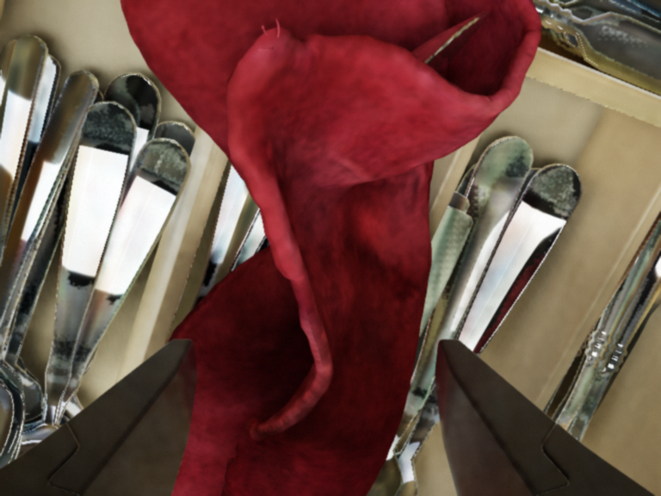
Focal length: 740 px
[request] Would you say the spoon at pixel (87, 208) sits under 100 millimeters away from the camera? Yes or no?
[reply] No.
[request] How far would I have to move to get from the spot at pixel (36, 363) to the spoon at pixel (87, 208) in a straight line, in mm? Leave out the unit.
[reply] 81
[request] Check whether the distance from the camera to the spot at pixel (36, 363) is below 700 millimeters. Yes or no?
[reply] Yes.
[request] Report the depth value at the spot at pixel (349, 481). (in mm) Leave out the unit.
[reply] 216
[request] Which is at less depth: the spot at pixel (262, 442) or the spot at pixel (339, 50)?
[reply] spot at pixel (339, 50)
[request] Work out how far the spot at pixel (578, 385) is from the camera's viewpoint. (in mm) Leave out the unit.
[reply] 299
